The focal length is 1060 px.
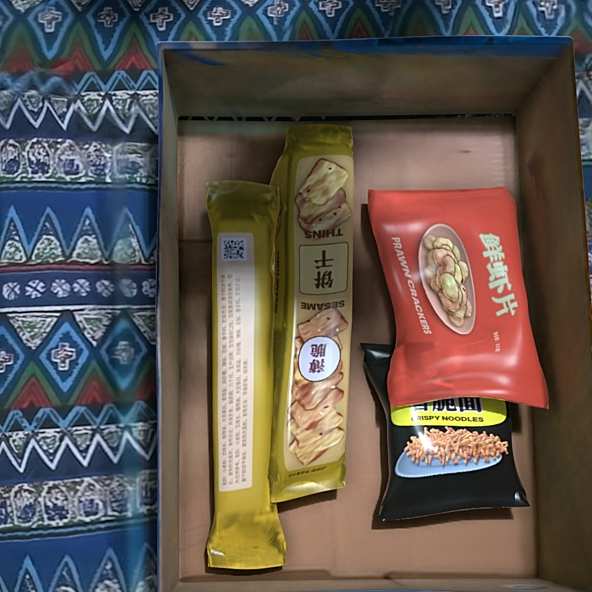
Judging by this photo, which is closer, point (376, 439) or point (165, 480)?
point (165, 480)

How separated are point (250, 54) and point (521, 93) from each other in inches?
7.33

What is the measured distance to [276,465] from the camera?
2.051 feet

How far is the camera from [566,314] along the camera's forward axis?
0.609 meters

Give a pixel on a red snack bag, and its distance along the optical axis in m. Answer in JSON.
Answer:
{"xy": [465, 233], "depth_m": 0.658}

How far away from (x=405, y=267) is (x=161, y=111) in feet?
0.607

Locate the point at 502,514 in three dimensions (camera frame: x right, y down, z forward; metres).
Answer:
(0.130, 0.137, 0.669)

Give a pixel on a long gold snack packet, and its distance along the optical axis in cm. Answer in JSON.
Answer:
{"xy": [247, 239], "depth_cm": 64.0}

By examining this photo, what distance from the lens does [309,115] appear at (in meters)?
0.709

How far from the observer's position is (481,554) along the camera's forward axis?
0.664 m

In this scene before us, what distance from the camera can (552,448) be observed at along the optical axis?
639 millimetres

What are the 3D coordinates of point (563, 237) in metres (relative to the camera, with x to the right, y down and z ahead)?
(0.154, -0.034, 0.614)

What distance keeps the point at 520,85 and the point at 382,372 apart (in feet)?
0.650

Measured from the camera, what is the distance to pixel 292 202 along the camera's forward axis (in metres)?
0.656

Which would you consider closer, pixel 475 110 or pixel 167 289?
pixel 167 289

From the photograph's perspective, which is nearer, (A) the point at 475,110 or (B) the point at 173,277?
(B) the point at 173,277

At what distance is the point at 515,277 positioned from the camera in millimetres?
646

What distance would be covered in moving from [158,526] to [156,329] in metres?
0.102

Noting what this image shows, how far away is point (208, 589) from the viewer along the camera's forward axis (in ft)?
1.986
